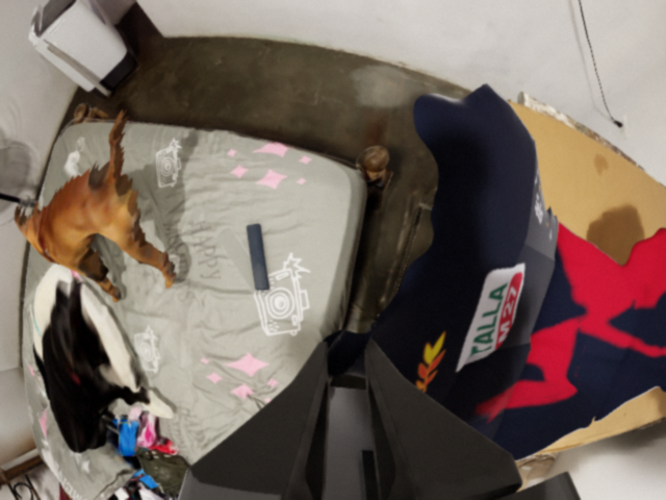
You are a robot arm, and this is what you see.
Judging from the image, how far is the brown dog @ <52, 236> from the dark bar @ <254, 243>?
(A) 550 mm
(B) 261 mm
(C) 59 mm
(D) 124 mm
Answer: (A)
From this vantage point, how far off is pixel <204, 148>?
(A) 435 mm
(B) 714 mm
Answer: (B)
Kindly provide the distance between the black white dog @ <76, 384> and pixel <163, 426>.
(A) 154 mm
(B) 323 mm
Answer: (B)
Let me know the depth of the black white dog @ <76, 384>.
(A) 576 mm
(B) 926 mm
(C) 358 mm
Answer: (A)
